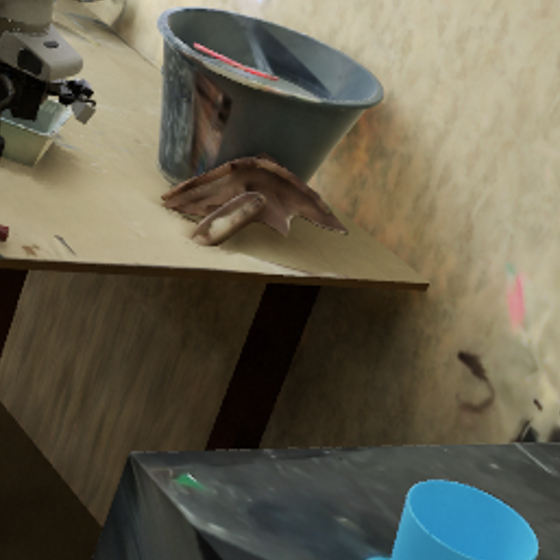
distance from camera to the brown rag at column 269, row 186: 208 cm
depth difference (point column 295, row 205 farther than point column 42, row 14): 33 cm
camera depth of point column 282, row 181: 207 cm
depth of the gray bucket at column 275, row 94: 201 cm
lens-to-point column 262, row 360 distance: 228 cm
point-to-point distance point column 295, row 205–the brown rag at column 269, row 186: 4 cm
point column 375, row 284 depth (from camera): 211 cm
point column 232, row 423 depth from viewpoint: 233 cm
